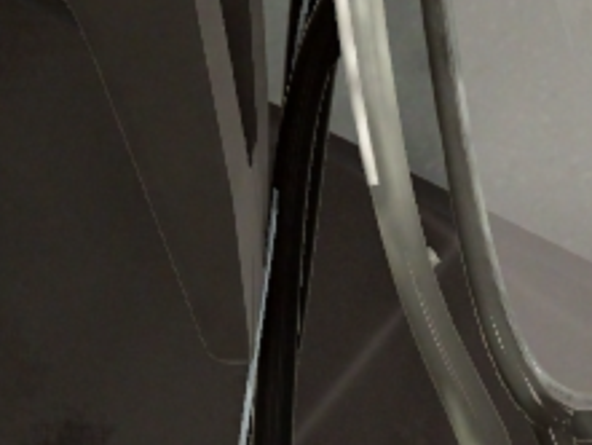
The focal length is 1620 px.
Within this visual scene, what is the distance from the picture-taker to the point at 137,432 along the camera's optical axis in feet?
0.643

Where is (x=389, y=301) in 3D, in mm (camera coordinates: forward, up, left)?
(199, -10, -12)

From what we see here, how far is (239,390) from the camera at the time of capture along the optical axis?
0.197 m

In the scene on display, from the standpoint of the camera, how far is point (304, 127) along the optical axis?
13.9 cm

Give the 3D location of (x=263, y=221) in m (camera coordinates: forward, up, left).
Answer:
(0.138, 0.000, 0.003)

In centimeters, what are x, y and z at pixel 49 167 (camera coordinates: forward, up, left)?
(21.1, 0.7, 3.1)

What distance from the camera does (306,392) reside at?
0.196 m

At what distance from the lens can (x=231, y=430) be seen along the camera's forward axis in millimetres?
195

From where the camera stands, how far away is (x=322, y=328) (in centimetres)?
19.9

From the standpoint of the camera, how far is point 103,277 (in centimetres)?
20.4

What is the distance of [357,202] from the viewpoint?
0.205 metres

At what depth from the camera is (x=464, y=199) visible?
12.2cm
